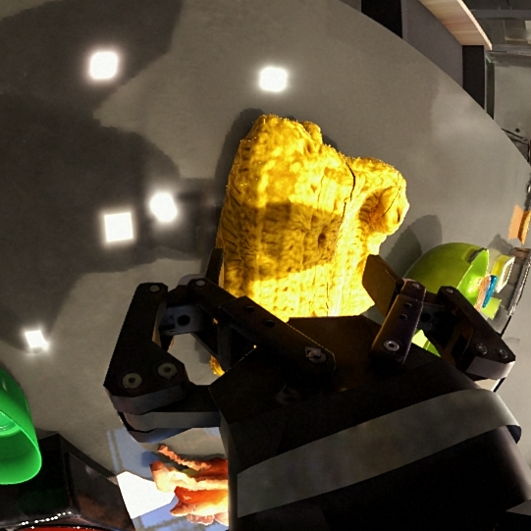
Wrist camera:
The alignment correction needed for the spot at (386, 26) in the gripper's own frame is 17.8 cm right and 25.5 cm up.
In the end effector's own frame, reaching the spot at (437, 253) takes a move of 19.1 cm right, 4.6 cm down and 9.0 cm forward.
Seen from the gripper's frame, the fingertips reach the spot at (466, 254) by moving 21.6 cm right, 3.7 cm down and 6.5 cm forward.
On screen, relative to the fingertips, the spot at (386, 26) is higher.
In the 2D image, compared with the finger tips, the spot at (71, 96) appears higher.
